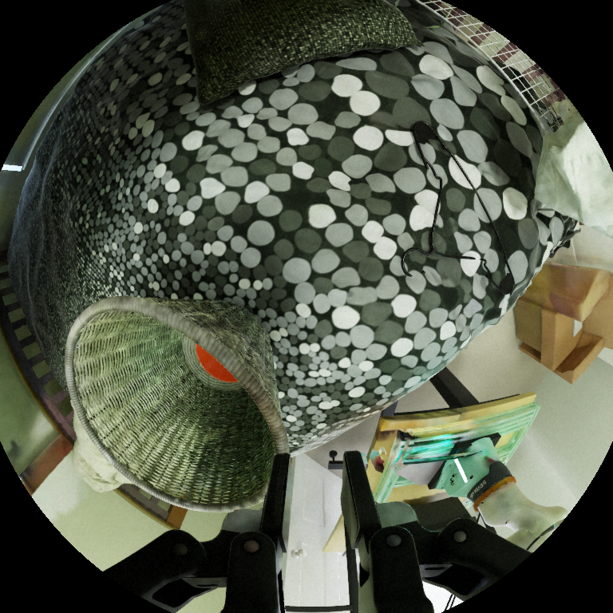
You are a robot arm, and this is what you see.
Q: How much further from the camera does the black hanger at (421, 128) appear to be than the wicker basket at (259, 405), in centimetres? Number only.
A: 13.4
Q: How much further from the camera does the spot at (61, 357) appear to be than the spot at (191, 196), in centimetres? Number only.
A: 13.0
Q: How much further from the camera does the spot at (216, 517) appear to be than the spot at (423, 128), in centimetres? Number only.
A: 53.8
Q: is the spot at (177, 199) further away than 19 cm from cam
True or false?
A: true
Q: What's the camera's distance to the spot at (286, 175), in centimetres? Number only.
A: 35.0
Q: Find the depth of the spot at (453, 236). (in centimetres) Number only.
A: 35.5
